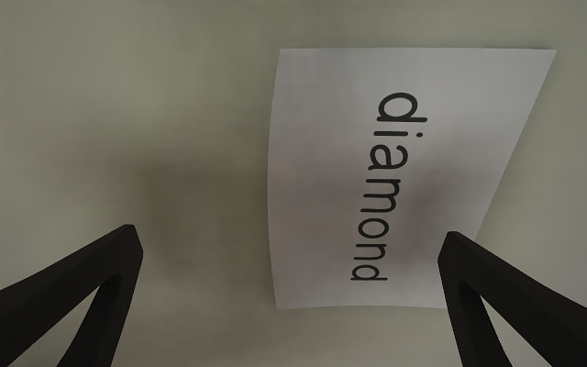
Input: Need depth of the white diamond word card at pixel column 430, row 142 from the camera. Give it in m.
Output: 0.126
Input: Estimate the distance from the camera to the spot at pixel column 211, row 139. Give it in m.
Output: 0.127
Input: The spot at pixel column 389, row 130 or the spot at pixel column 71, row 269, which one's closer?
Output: spot at pixel column 71, row 269
